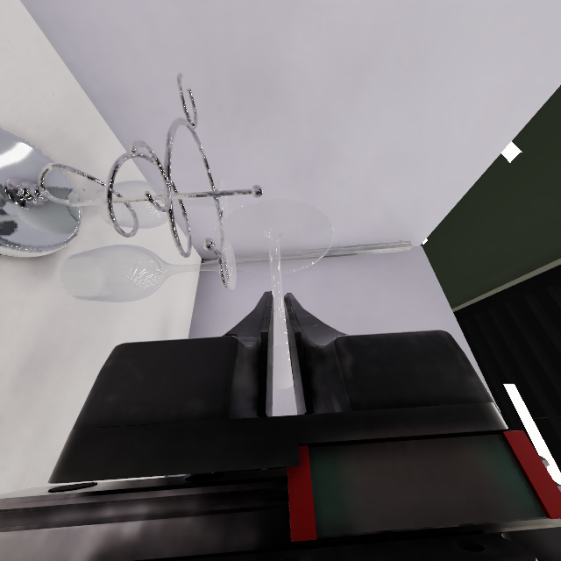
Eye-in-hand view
From the camera's viewpoint, the closer of the wine glass rack near column 39, row 218 and the point at column 191, row 162 is the wine glass rack near column 39, row 218.
The camera sees the point at column 21, row 86 at a depth of 267 mm.
The real-world distance between the wine glass rack near column 39, row 218 and the point at column 196, row 64 is approximately 360 mm.
The distance from the camera to the point at column 196, row 64 is 357 mm.
From the point at column 191, row 162 to the point at column 21, row 86 it is 272 mm.
